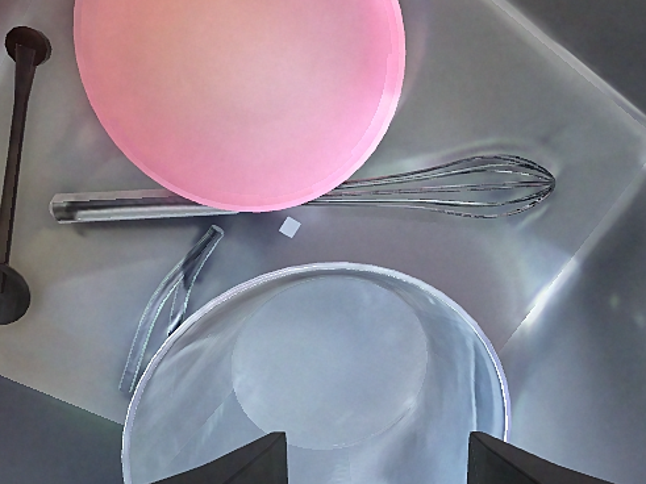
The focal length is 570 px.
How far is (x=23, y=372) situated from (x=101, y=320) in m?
0.074

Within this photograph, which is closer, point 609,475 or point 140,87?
point 609,475

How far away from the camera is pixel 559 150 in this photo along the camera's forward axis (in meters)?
0.426

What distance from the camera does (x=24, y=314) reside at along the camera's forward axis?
17.13 inches

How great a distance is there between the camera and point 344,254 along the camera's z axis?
440mm

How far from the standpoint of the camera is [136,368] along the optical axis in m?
0.445

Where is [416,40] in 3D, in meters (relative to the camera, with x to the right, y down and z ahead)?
(0.065, -0.140, 0.394)

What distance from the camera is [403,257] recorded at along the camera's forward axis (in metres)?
0.444

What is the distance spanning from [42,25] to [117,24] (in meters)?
0.053

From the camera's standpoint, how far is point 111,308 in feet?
1.439

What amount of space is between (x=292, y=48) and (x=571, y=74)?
20.3 cm

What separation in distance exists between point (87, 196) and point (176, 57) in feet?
0.361

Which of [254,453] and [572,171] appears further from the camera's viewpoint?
[572,171]

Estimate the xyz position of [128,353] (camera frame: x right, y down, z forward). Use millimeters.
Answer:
(-150, 87, 451)

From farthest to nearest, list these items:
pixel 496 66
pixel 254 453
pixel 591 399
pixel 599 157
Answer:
1. pixel 599 157
2. pixel 496 66
3. pixel 591 399
4. pixel 254 453

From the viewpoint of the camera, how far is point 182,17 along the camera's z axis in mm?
375

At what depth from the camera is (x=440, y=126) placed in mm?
414
